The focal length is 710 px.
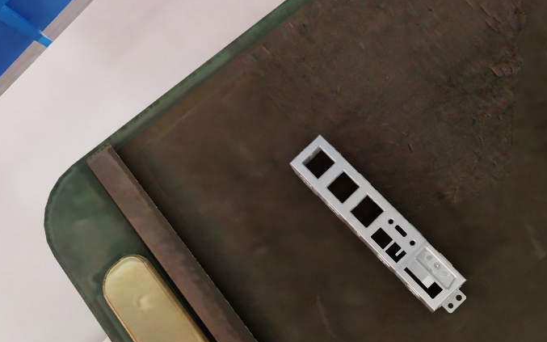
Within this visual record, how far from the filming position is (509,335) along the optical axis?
419 mm

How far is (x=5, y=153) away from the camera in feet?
2.029

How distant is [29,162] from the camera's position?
0.614 meters

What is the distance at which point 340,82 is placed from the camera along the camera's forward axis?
474 millimetres

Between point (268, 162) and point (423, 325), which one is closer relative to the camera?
point (423, 325)

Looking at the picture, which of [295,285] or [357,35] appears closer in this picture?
[295,285]

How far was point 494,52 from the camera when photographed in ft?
1.511

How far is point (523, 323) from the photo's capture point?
41.9 centimetres

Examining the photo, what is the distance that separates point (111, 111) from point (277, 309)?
0.846ft

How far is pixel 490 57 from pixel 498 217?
0.341 feet

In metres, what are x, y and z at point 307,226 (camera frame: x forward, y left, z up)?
(0.455, -0.022, -0.036)

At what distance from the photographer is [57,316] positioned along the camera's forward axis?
1.919 ft

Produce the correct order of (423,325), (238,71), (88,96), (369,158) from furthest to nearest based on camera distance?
1. (88,96)
2. (238,71)
3. (369,158)
4. (423,325)

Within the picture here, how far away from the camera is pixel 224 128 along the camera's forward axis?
48.0 cm

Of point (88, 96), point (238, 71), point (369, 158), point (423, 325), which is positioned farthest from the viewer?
point (88, 96)

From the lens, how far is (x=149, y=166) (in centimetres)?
48.3

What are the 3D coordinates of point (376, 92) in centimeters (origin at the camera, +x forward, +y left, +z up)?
(46.8, -6.8, 5.1)

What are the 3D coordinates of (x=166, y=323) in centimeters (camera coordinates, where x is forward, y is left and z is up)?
(44.7, 6.8, -9.6)

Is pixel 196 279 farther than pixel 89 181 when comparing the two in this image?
No

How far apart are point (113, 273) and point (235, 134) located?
0.395 feet

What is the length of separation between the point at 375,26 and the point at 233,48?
0.097 metres

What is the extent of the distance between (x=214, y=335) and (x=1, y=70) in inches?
10.06

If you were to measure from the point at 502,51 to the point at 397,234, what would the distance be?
0.470 ft
